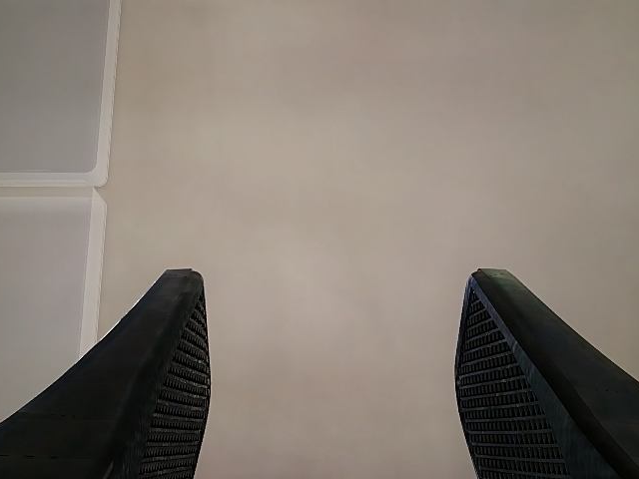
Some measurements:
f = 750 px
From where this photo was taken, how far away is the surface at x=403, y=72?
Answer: Somewhere near 27.1 cm.
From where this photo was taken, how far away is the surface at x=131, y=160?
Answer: Somewhere near 26.1 cm.
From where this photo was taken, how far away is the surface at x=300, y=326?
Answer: Somewhere near 24.7 cm.
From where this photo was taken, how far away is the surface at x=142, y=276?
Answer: Somewhere near 25.0 cm.
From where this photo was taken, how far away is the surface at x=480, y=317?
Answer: Somewhere near 10.8 cm.
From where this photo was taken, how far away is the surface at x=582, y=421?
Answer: Somewhere near 7.6 cm.
